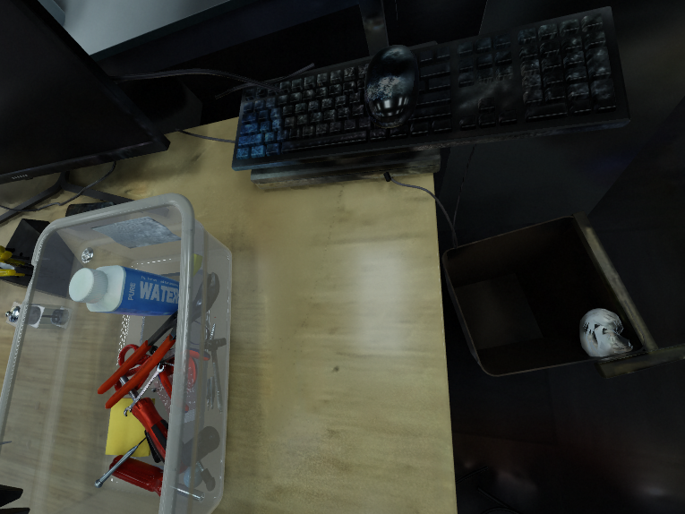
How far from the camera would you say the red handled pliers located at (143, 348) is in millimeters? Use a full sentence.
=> The red handled pliers located at (143, 348) is at a depth of 442 mm.
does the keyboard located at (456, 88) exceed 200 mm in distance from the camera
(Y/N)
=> Y
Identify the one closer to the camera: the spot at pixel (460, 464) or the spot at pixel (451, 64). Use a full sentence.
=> Out of the spot at pixel (460, 464) and the spot at pixel (451, 64), closest to the camera is the spot at pixel (451, 64).
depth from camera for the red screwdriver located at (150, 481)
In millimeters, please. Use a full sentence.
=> The red screwdriver located at (150, 481) has a depth from the camera of 394 mm.
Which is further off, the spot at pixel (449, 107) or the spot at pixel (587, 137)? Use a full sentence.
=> Measured from the camera, the farther of the spot at pixel (449, 107) and the spot at pixel (587, 137) is the spot at pixel (587, 137).
